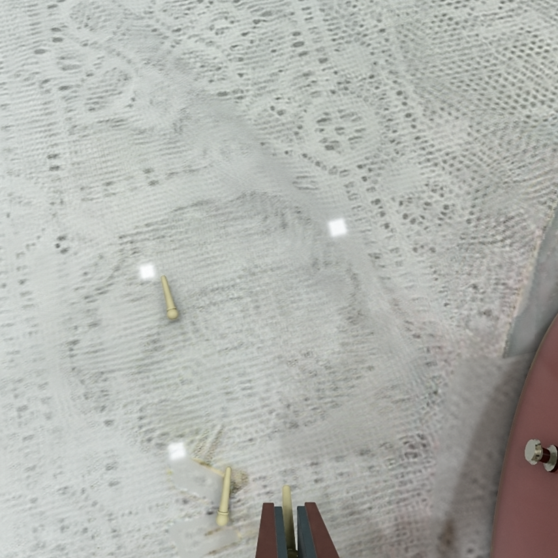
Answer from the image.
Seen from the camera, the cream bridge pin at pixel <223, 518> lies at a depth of 222 mm.
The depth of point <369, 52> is 297 mm.
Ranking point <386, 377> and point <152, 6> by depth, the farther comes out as point <152, 6>.
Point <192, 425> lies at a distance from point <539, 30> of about 385 mm.
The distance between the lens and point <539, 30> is 307 mm.
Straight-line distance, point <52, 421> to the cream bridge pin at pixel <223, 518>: 117 mm.
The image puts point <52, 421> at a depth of 234 mm.
